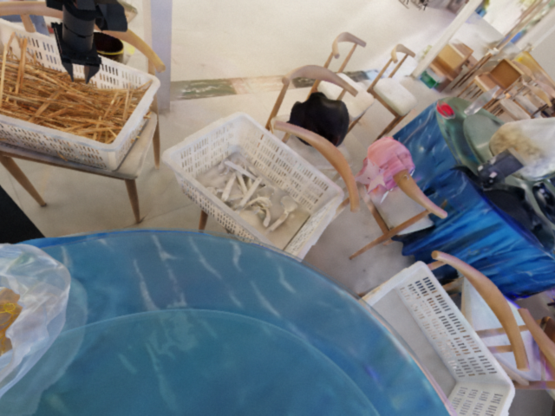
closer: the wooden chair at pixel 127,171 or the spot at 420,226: The wooden chair at pixel 127,171
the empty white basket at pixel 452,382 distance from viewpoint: 1.005 m
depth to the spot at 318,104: 1.337 m
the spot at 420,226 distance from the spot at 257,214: 0.973 m
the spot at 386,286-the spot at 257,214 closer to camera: The spot at 386,286
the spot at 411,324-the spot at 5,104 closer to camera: The spot at 5,104
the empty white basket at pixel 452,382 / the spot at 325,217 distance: 0.865 m
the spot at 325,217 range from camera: 0.942 m
